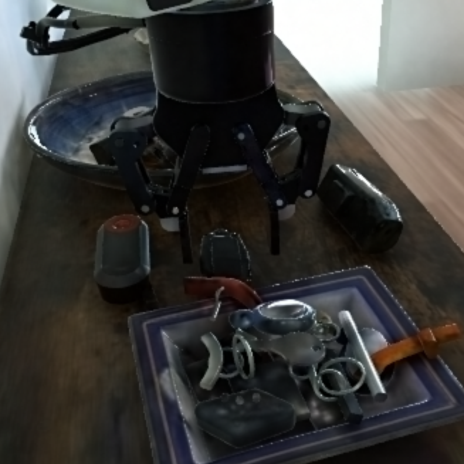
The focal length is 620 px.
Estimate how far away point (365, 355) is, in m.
0.342
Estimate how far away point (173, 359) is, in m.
0.367
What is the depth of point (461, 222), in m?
1.977
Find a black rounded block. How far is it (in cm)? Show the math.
Position in the image: (124, 234)
Opposite edges: (95, 267), (148, 259)
Span in the image = sqrt((148 - 95)^2 + (267 - 259)^2) = 54 px
Real span: about 3.8 cm
Depth = focal length * real span / span in the image = 620 * 3.8 / 54 = 43.6 cm
